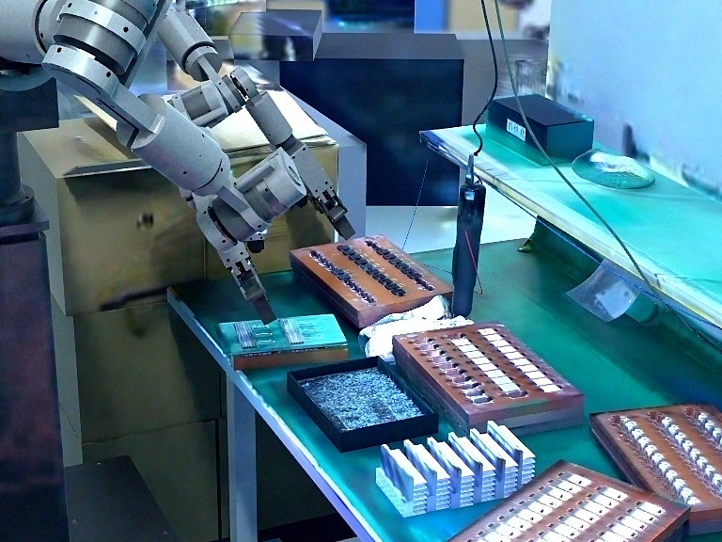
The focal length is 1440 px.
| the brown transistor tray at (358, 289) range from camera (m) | 2.47 |
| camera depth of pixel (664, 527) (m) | 1.77 |
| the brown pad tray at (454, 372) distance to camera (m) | 2.17 |
